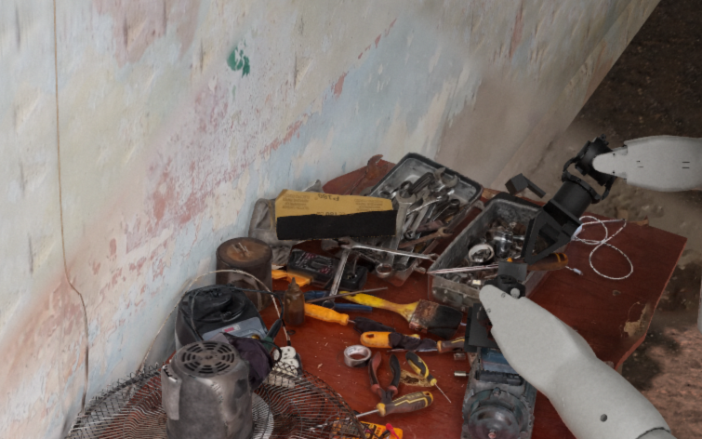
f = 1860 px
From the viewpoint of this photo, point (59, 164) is 2.56 metres away.
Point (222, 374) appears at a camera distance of 2.64 metres.
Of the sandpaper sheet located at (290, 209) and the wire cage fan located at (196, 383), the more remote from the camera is the sandpaper sheet.
